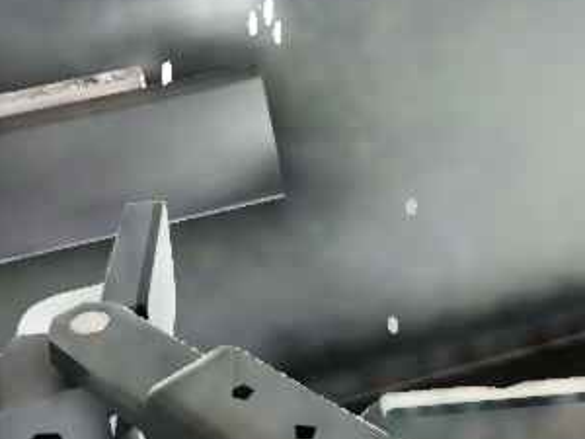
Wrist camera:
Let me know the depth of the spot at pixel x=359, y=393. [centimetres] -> 25.5 centimetres
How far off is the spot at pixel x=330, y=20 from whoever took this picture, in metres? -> 0.237 metres
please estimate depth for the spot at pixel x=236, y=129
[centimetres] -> 22.7 centimetres
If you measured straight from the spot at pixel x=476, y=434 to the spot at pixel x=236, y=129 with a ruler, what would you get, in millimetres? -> 148 millimetres
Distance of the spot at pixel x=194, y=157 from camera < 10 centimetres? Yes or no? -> no
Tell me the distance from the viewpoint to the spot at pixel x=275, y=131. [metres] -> 0.240 metres
